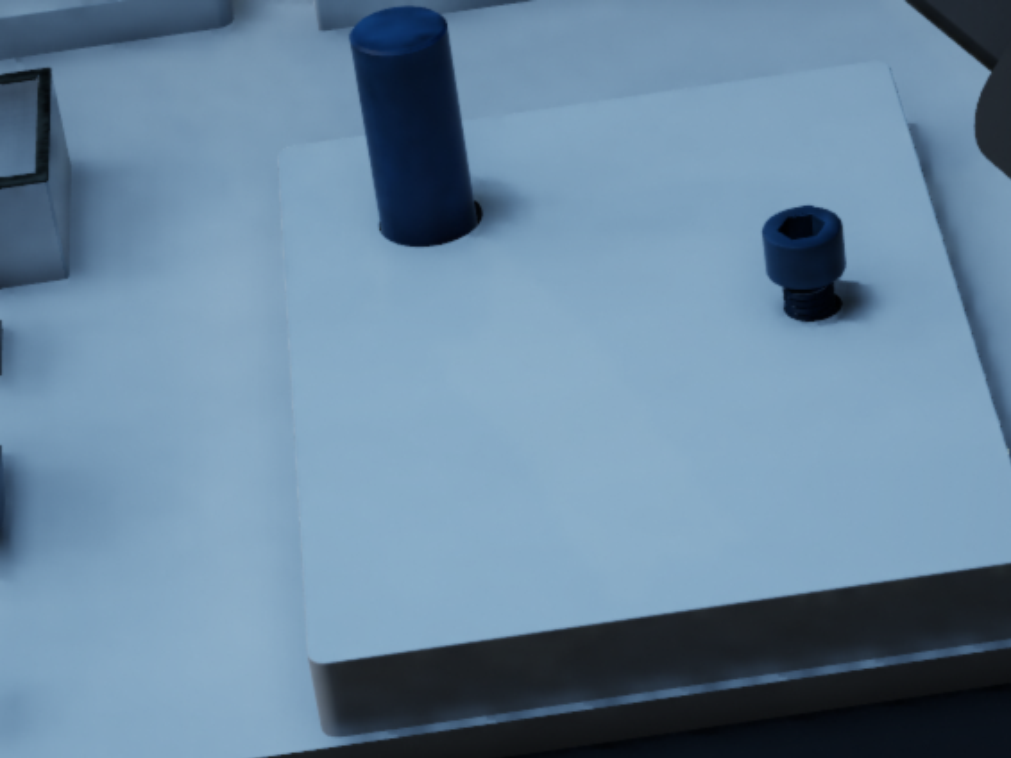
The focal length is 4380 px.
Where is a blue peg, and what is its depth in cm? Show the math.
Pixel: (410, 179)
Endpoints: (394, 7), (434, 246)
Apparent span = sqrt((434 - 394)^2 + (246 - 7)^2) = 242 px
Real span ≈ 4.0 cm
Distance = focal length * real span / apparent span = 4380 * 4.0 / 242 = 72.4 cm
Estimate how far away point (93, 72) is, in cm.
80.9
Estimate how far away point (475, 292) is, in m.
0.704
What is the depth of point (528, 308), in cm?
69.8
